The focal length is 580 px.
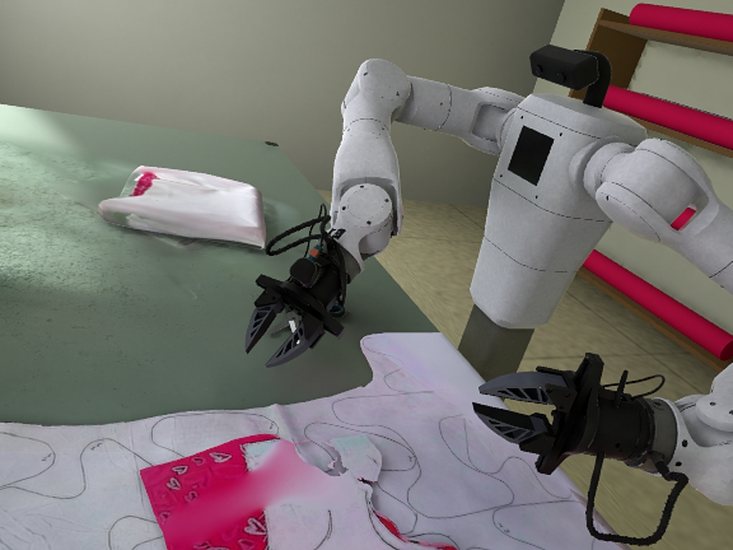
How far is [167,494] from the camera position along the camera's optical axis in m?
0.658

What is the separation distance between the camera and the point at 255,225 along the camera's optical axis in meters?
1.336

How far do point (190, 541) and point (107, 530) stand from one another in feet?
0.280

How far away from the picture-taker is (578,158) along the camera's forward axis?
3.078 ft

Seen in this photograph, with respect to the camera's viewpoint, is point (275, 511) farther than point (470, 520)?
No

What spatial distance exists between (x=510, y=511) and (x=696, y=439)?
26.1 cm

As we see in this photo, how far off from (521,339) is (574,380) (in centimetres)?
57.2

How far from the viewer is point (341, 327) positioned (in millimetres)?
797

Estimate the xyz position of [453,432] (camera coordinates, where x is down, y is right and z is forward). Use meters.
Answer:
(0.241, 0.133, 0.894)

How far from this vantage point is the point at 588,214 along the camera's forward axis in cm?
99.9

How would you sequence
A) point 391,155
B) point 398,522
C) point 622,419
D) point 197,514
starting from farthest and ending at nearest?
point 391,155 > point 398,522 > point 197,514 > point 622,419

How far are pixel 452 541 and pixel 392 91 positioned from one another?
2.346 feet

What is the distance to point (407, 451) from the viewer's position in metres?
0.828

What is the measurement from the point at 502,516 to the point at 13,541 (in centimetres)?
55.9

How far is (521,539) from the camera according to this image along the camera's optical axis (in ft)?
2.407

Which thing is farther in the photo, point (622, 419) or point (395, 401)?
point (395, 401)

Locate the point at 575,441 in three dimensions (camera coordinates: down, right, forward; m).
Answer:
(0.170, 0.214, 0.598)

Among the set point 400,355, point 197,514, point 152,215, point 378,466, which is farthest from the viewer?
point 152,215

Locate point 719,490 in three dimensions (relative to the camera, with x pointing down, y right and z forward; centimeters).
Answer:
(21.7, 35.5, 59.0)

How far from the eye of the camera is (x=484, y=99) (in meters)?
1.140

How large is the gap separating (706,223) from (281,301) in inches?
23.81

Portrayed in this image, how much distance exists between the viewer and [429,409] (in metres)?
0.932
